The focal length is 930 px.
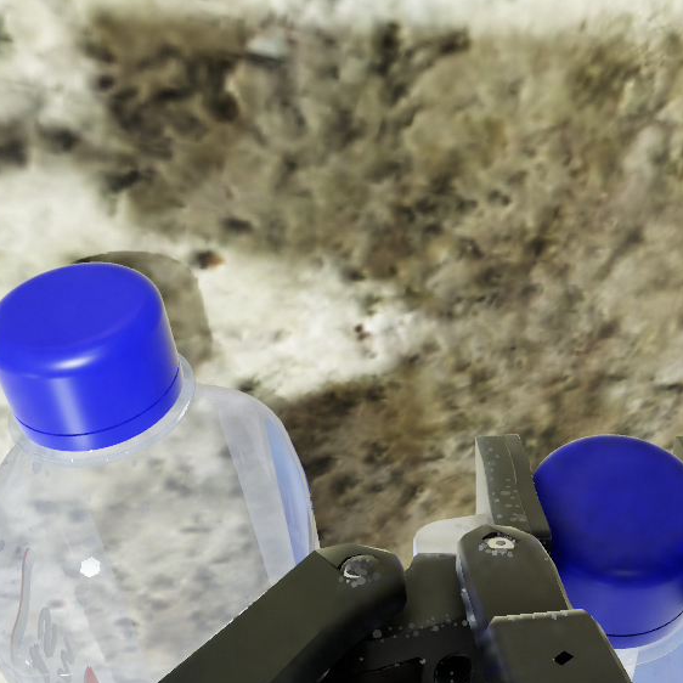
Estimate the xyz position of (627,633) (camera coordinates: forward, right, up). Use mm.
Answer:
(141, 44, -45)

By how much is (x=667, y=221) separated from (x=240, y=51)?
0.360 ft

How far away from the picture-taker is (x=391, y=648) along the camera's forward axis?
114 millimetres

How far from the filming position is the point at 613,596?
13.4cm

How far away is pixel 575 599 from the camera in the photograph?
5.47 inches

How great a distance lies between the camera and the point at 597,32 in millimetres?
183

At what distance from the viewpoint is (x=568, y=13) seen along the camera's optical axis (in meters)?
0.18

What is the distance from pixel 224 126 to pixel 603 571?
0.353 ft

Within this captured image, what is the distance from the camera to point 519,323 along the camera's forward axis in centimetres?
22.8

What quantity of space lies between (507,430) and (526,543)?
131mm

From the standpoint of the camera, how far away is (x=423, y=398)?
236 millimetres

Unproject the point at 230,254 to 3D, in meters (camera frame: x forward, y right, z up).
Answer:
(0.199, -0.023, 0.018)

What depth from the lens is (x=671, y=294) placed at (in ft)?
0.76

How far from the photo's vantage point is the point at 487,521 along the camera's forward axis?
0.460 feet

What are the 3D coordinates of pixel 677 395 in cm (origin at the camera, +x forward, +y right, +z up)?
(25.7, 9.6, -1.6)

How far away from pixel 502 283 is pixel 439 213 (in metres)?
0.03

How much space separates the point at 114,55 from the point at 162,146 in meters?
0.02
